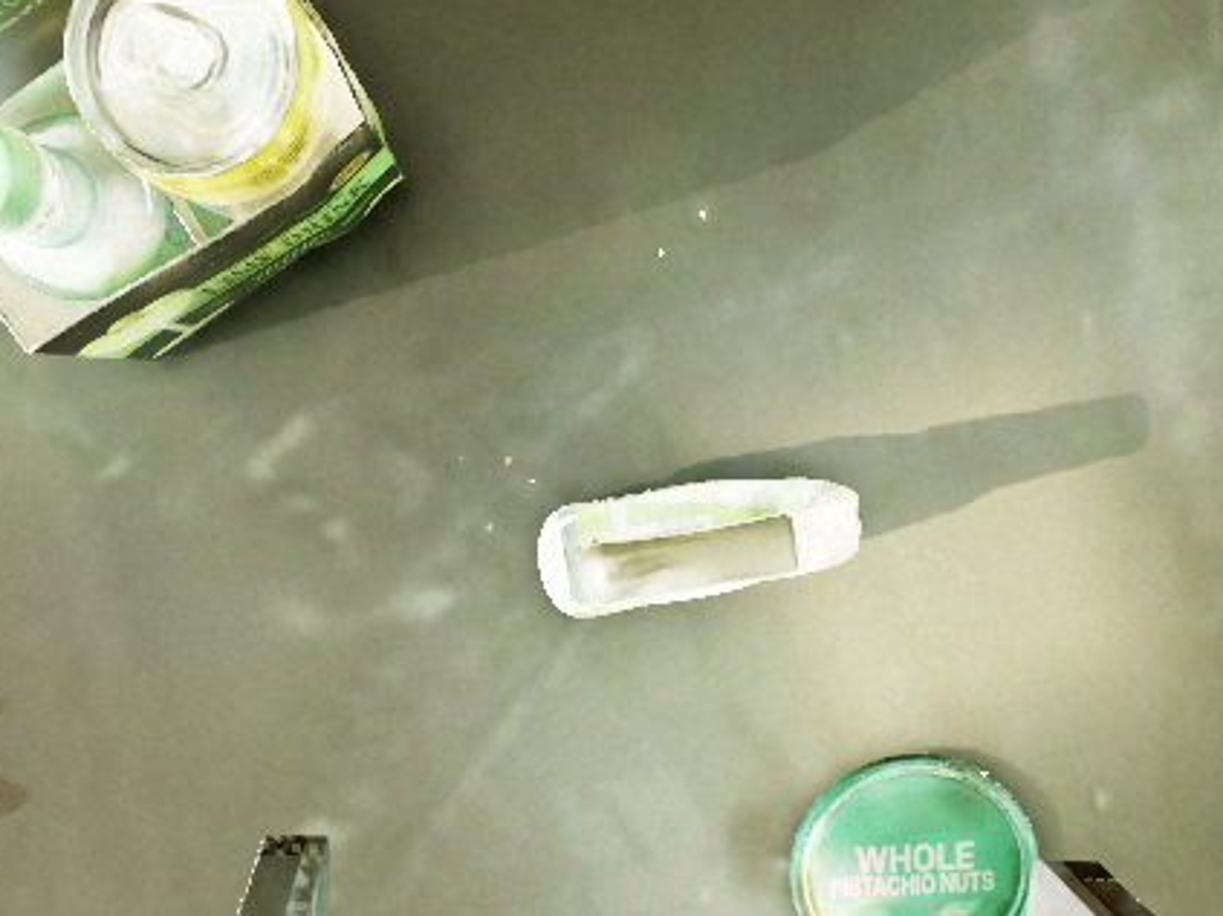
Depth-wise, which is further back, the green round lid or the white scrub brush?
green round lid
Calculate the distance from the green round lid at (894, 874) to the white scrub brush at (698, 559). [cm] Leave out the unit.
16.1
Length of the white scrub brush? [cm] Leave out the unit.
10.2
